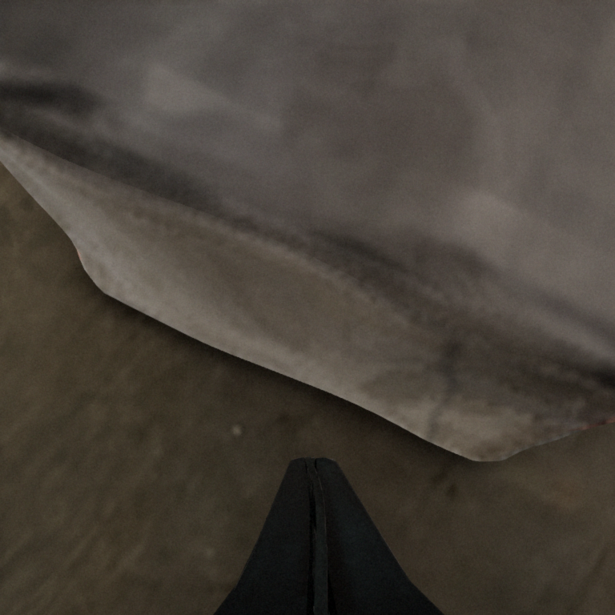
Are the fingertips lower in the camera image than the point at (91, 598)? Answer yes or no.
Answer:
no
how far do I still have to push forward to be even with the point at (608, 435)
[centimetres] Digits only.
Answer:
4.4
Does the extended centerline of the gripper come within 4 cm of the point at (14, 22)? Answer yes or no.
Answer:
no
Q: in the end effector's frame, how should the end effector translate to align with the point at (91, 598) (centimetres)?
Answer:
left by 4.6, down by 5.0
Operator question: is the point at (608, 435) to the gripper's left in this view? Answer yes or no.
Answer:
no
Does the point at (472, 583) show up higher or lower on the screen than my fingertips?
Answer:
lower
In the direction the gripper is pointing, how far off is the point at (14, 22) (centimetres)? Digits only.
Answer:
1.5
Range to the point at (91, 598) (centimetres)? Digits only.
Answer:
13.7
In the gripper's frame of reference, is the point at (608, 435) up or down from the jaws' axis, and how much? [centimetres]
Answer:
down by 2.8
